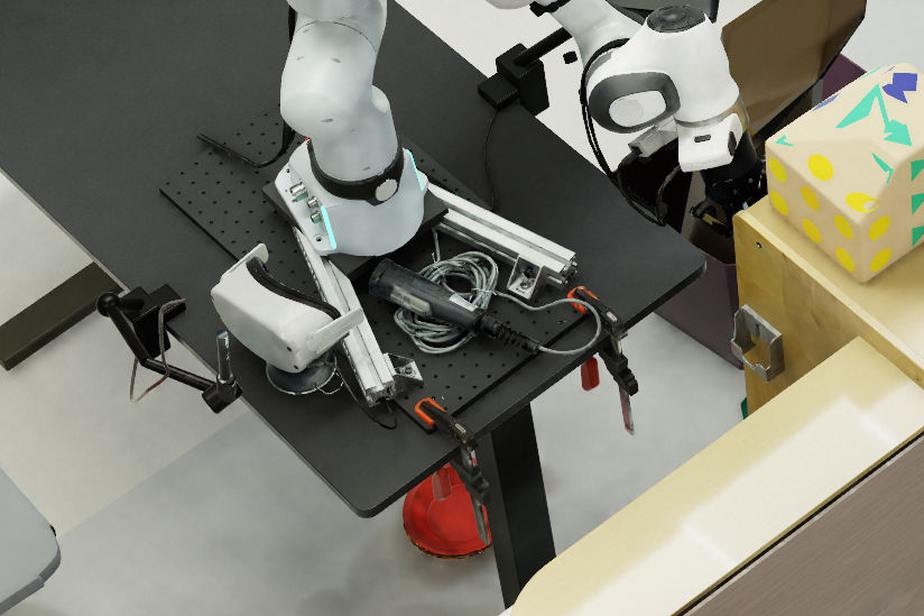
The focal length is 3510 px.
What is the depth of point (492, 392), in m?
4.624
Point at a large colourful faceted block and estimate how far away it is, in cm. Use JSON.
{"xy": [868, 135], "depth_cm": 416.7}
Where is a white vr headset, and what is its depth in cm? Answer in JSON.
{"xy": [249, 315], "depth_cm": 456.0}
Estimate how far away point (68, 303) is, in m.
5.697
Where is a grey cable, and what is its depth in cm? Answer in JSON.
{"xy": [456, 261], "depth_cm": 471.2}
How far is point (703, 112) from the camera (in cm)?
429.6
